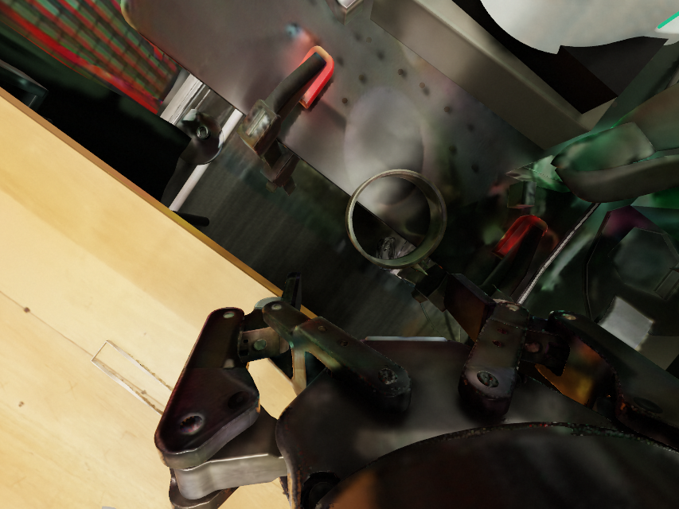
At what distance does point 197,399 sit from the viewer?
67 millimetres

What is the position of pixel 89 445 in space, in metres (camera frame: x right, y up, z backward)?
(-0.231, -0.176, -0.231)

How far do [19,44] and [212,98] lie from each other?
75.4 cm

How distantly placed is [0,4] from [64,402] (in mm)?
720

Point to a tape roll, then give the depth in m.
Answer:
(413, 262), 0.236 m

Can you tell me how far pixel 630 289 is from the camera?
10.61 inches

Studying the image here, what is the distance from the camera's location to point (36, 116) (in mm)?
227

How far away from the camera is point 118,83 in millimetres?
702

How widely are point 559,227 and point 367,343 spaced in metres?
0.264

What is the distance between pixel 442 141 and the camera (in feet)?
0.841

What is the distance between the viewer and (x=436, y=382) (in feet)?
0.265

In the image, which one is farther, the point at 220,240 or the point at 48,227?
the point at 220,240

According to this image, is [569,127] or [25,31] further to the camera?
[25,31]

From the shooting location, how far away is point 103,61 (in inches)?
25.24

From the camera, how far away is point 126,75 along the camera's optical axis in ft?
2.339

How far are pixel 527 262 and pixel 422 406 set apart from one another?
0.202 metres

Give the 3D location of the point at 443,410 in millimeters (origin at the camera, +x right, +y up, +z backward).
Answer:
(26, -40, -72)

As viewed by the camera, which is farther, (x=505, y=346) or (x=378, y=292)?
(x=378, y=292)
